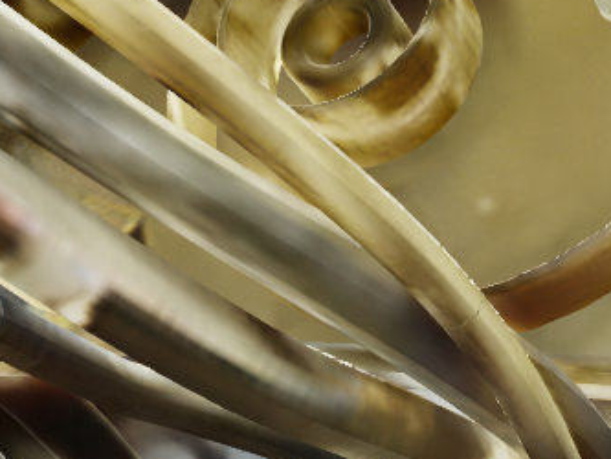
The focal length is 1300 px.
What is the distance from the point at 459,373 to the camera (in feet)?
0.585

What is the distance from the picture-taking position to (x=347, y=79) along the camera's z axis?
222 millimetres

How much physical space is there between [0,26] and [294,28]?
0.296ft

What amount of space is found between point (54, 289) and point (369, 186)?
4.1 cm

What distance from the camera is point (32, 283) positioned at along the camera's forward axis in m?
0.159

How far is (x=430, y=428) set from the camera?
19.9 cm

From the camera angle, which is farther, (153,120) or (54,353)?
(54,353)

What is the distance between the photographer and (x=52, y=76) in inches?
5.90

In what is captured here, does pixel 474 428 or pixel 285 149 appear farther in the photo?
pixel 474 428

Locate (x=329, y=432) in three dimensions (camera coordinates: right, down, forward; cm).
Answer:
(0.3, 2.9, 18.6)

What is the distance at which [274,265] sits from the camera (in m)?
0.163

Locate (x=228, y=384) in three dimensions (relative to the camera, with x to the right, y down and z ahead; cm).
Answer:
(-1.0, 2.1, 17.4)

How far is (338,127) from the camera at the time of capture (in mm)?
214

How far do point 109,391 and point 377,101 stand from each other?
0.063 metres

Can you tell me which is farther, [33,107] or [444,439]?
[444,439]

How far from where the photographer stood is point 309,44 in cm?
23.2
